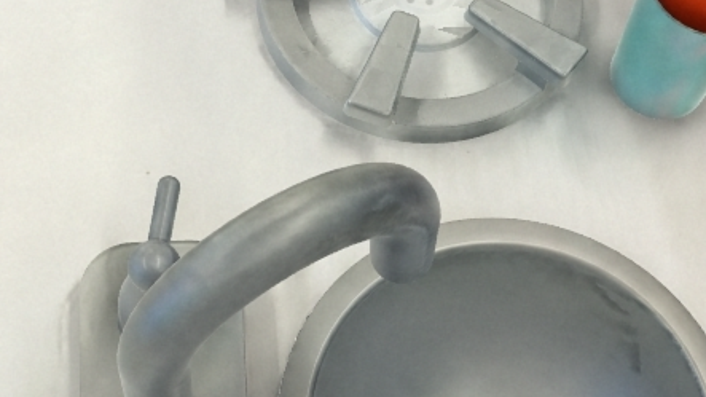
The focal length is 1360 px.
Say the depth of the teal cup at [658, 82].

516 mm.

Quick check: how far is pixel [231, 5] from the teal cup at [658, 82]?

170 mm.

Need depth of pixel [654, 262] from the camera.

515 mm.

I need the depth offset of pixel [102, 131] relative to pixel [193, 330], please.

187 mm.

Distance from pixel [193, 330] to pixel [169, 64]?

222 mm.

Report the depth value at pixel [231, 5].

548 mm.

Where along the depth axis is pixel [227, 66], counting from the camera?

536 mm.

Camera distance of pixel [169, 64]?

534 mm.

